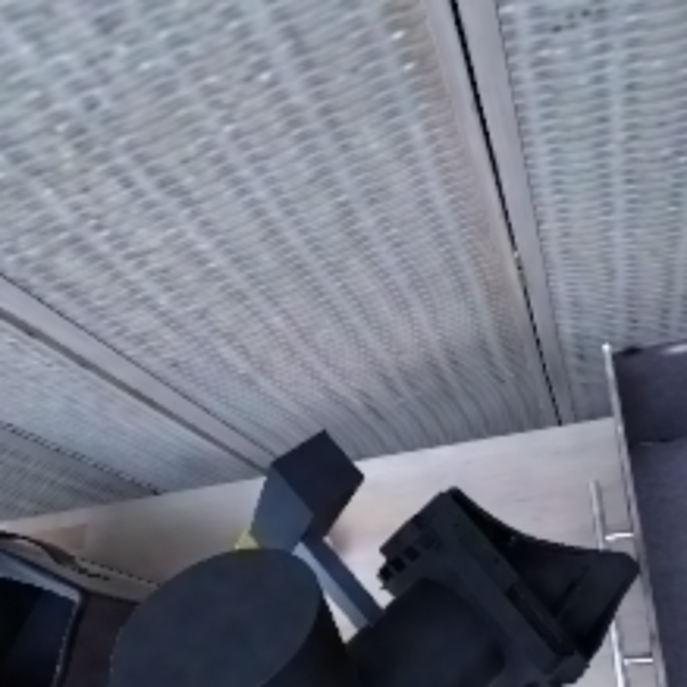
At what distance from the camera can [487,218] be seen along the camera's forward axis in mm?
570

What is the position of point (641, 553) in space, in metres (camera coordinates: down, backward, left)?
(0.130, -0.323, -0.186)

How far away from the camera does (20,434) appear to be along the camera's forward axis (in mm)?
1071

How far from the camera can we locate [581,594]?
259 millimetres

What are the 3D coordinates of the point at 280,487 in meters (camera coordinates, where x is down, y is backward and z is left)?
(0.056, -0.233, 0.020)

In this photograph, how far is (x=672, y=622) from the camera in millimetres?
445

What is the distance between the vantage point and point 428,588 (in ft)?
0.782

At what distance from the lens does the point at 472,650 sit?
21.7 cm

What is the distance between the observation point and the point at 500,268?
0.624 m

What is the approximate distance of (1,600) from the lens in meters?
0.783

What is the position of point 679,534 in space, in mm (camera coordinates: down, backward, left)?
(177, -481, -315)

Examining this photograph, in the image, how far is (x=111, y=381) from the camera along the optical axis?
68.5cm
